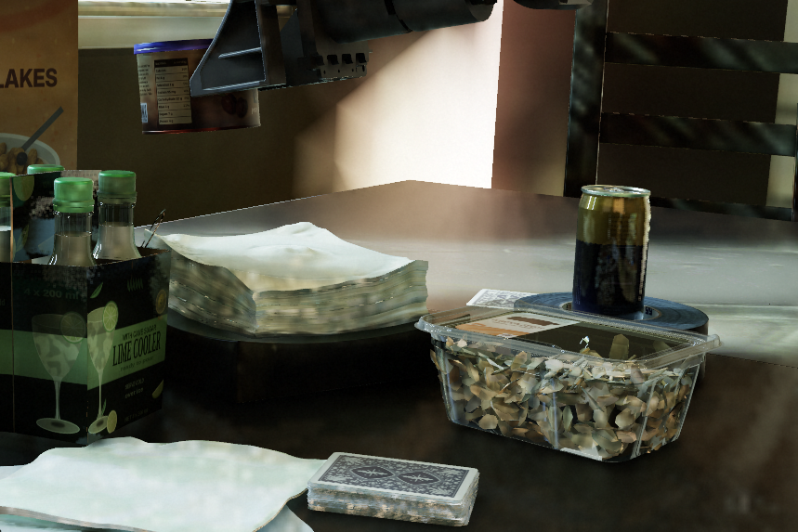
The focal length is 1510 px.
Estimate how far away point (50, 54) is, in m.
1.186
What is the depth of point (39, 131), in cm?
118.7
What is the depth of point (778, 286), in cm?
161.9
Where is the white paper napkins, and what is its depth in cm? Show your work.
Location: (143, 499)
Endpoints: (6, 477), (303, 492)
Apparent size = √((303 − 6)² + (492 − 477)²) = 297 px
Physical size ≈ 17.3 cm
Depth = focal length × physical size / apparent size = 1510 × 17.3 / 297 = 88.0 cm
